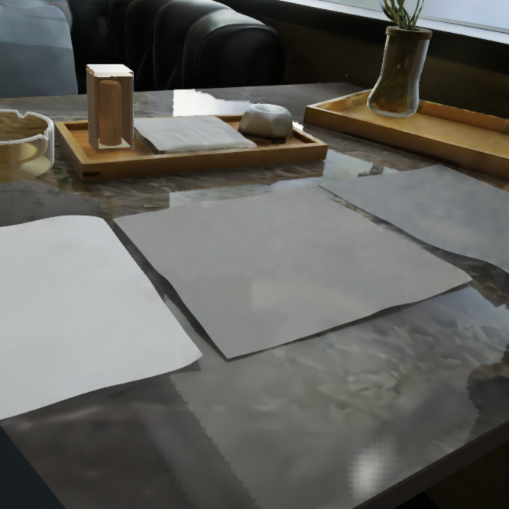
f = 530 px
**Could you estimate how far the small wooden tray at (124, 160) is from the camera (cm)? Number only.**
50.4

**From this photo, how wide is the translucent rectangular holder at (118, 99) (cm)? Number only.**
4.8

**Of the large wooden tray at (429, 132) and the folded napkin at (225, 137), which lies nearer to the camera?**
folded napkin

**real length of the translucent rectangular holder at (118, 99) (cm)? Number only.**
7.5

